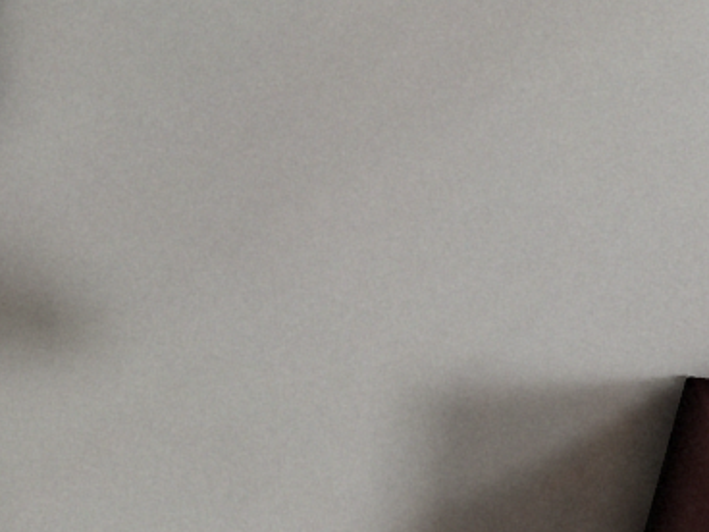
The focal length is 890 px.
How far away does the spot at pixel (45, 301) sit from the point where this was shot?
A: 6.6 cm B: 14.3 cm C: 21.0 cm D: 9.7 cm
B: 14.3 cm
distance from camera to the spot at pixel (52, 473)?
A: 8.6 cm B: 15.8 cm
B: 15.8 cm
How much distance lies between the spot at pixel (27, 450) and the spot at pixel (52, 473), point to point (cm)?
0.6 cm
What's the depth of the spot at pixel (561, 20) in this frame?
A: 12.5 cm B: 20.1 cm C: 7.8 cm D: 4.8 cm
A: 12.5 cm
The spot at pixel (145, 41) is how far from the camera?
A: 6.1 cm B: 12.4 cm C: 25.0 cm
B: 12.4 cm
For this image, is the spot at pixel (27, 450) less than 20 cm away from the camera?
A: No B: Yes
B: Yes
